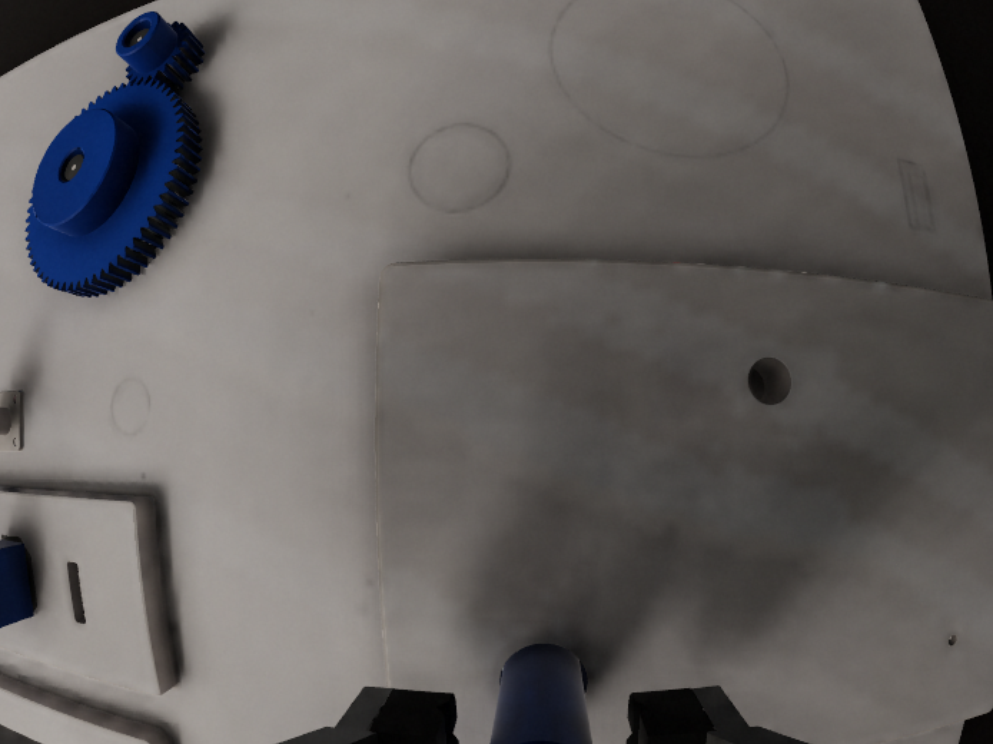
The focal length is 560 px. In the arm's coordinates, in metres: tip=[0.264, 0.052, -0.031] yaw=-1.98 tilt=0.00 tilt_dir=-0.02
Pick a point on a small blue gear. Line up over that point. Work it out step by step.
Small blue gear: at (172, 55)
Spot straight below the gripper: (542, 659)
Error right in the picture ≈ -0.101 m
Error up in the picture ≈ 0.151 m
Picture right, in the arm's axes = (cos(yaw), sin(yaw)) = (cos(-1.98), sin(-1.98)) = (-0.398, -0.917)
Picture up, in the arm's axes = (-sin(yaw), cos(yaw)) = (0.917, -0.398)
Move = error right · picture right + error up · picture up = -0.101 · (-0.398, -0.917) + 0.151 · (0.917, -0.398) = (0.179, 0.033) m
Goal = tip + move = (0.264, 0.052) + (0.179, 0.033) = (0.443, 0.085) m
Length of the move = √(0.179² + 0.033²) = 0.182 m
Lined up already (within 0.02 m)? 0.182 ≥ 0.02, so no
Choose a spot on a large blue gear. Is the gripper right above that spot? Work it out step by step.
Large blue gear: at (136, 176)
Spot straight below the gripper: (542, 659)
Error right in the picture ≈ -0.103 m
Error up in the picture ≈ 0.114 m
Picture right, in the arm's axes = (cos(yaw), sin(yaw)) = (cos(-1.98), sin(-1.98)) = (-0.398, -0.917)
Picture up, in the arm's axes = (-sin(yaw), cos(yaw)) = (0.917, -0.398)
Move = error right · picture right + error up · picture up = -0.103 · (-0.398, -0.917) + 0.114 · (0.917, -0.398) = (0.146, 0.049) m
Goal = tip + move = (0.264, 0.052) + (0.146, 0.049) = (0.410, 0.101) m
Length of the move = √(0.146² + 0.049²) = 0.154 m
Lined up (within 0.02 m)? 0.154 ≥ 0.02, so no
